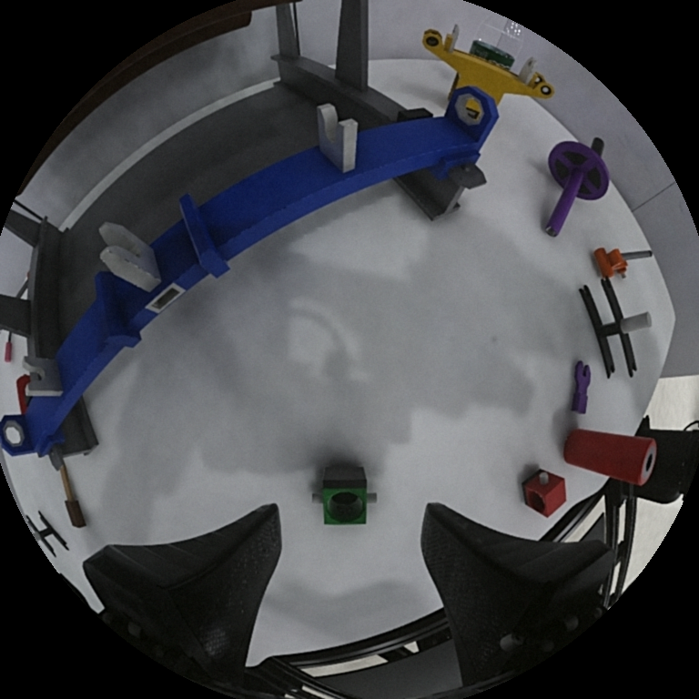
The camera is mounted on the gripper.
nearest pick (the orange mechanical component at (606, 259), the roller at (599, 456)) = roller
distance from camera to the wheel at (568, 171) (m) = 0.144
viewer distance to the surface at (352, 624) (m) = 0.115
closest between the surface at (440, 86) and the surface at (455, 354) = surface at (455, 354)
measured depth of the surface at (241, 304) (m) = 0.143
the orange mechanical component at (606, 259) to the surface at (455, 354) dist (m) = 0.206
